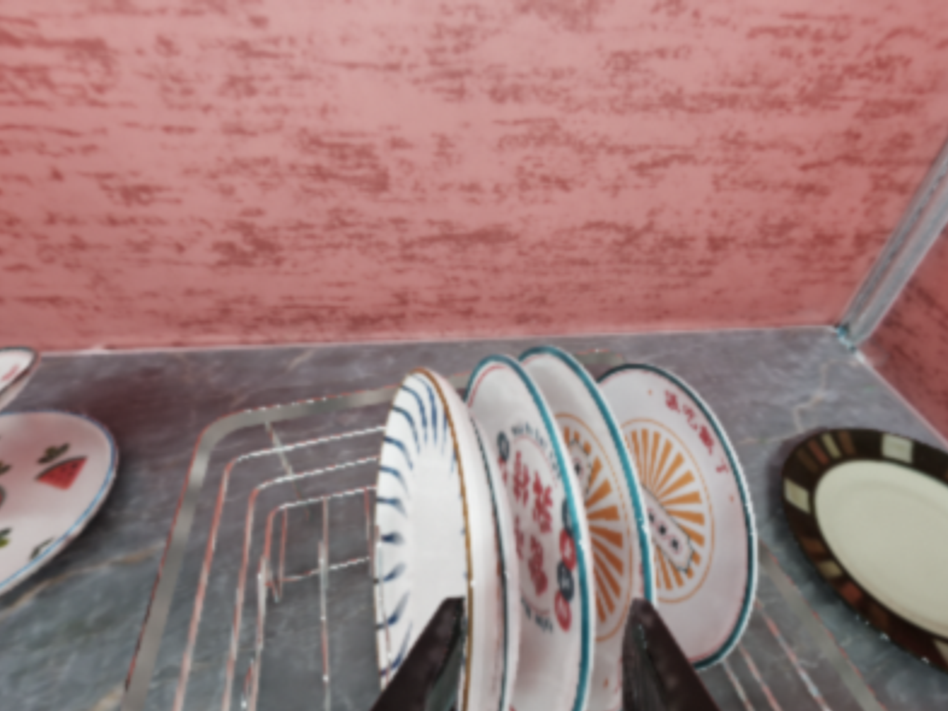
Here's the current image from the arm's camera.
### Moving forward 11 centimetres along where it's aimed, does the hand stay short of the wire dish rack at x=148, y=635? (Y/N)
N

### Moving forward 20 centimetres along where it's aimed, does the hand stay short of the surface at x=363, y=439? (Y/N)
Y

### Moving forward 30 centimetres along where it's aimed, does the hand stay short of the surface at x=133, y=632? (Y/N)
N

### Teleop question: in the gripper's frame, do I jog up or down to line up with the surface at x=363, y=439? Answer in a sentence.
In gripper coordinates, pointing straight at the surface at x=363, y=439 requires the gripper to move down.

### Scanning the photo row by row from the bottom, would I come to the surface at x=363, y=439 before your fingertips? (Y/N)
N.

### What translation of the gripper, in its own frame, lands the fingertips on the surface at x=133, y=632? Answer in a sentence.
Shift 27.7 centimetres left, 19.7 centimetres down and 13.4 centimetres forward.

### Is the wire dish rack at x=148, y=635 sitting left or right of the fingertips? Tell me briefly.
left

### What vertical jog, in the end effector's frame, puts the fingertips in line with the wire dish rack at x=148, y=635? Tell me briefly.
Roughly 10.7 centimetres down.

